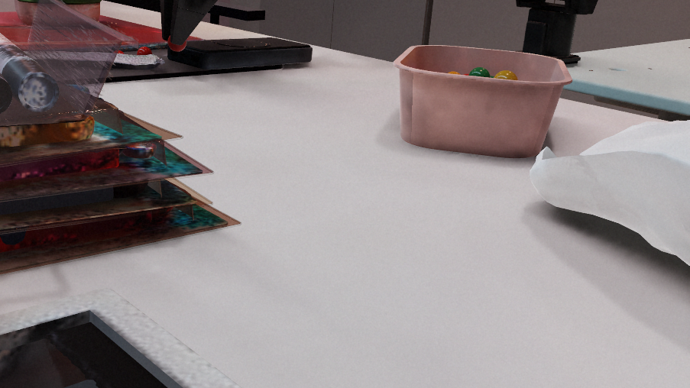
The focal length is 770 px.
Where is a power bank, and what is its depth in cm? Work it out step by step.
Location: (229, 51)
Endpoints: (167, 56), (312, 49)
Apparent size = sqrt((312 - 167)^2 + (56 - 49)^2) = 145 px
True size ≈ 15.2 cm
Depth = focal length * true size / apparent size = 770 * 15.2 / 145 = 80.7 cm
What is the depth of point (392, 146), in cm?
52.4
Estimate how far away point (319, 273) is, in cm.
31.8
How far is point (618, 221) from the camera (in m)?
0.361
